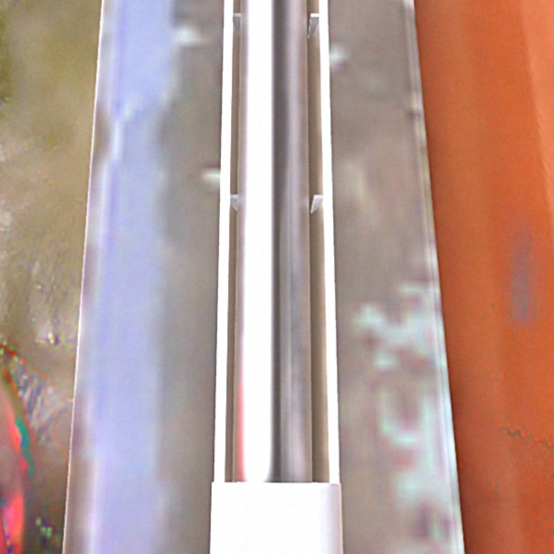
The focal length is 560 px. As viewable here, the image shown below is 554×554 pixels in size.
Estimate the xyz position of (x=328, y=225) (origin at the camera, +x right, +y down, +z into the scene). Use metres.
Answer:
(0.015, -0.015, 0.171)

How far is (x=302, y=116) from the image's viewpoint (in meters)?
0.180

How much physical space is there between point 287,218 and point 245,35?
66 mm

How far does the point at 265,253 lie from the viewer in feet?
0.526

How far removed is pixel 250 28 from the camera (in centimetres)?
18.9

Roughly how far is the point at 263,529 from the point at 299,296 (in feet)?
0.208

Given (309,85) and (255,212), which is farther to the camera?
(309,85)

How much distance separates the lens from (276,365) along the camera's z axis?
14.9 cm

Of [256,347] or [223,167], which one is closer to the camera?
[256,347]

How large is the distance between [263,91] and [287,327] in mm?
74

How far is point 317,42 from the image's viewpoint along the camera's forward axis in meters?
0.199

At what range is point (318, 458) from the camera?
0.513ft

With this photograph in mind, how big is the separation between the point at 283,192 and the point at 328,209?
0.60 inches

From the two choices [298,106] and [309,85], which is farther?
[309,85]

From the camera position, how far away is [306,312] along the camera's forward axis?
160mm

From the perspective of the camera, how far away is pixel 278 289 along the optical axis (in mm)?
157

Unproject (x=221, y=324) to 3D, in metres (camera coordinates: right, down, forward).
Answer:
(-0.016, 0.014, 0.159)
